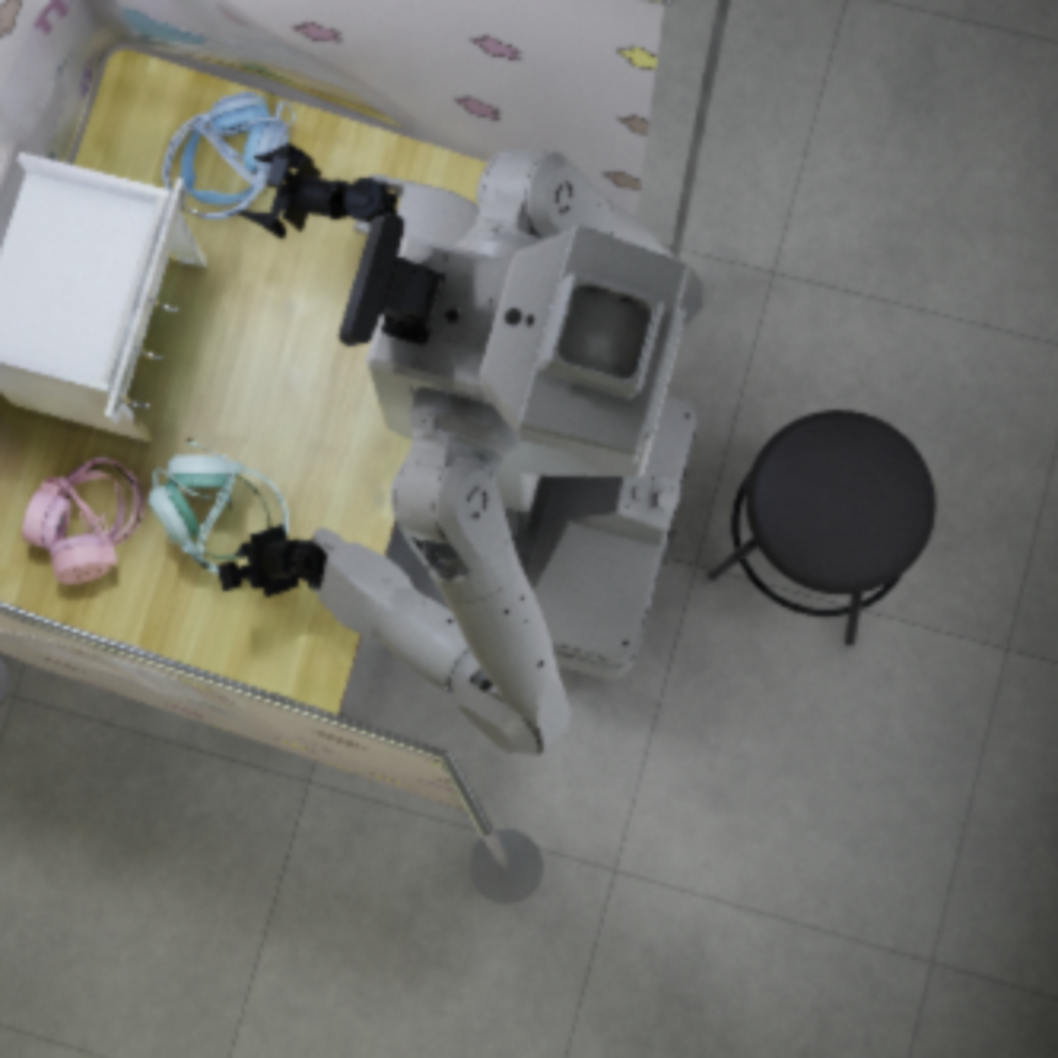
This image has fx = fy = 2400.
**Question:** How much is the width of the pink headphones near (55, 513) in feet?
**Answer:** 0.6 feet

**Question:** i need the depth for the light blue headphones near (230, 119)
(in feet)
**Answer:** 13.0 feet

